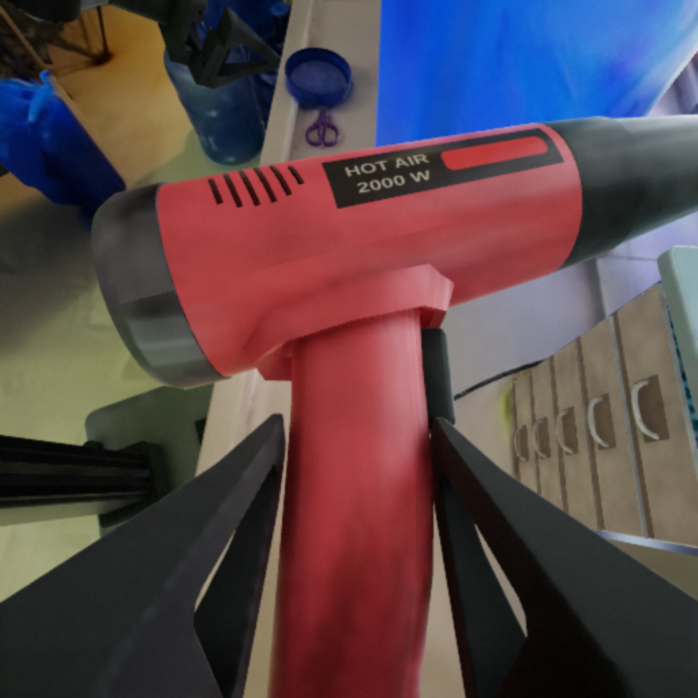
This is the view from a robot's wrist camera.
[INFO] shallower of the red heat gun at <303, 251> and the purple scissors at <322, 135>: The red heat gun.
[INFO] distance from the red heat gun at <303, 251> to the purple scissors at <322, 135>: 64.3 centimetres.
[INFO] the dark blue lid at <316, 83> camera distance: 69.6 centimetres.
